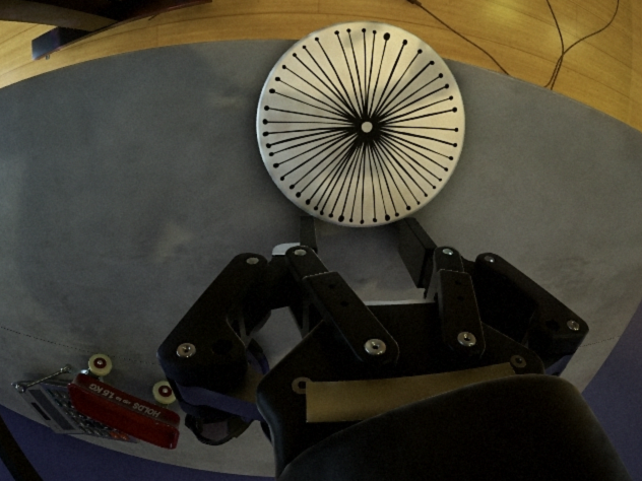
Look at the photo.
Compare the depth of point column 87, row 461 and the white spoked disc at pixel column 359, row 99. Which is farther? point column 87, row 461
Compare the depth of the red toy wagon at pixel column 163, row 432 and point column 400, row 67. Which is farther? the red toy wagon at pixel column 163, row 432
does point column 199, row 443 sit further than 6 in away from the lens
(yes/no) yes
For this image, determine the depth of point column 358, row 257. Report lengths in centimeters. 18.1 cm
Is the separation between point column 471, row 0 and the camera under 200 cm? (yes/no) yes
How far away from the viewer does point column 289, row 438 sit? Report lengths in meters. 0.056 m
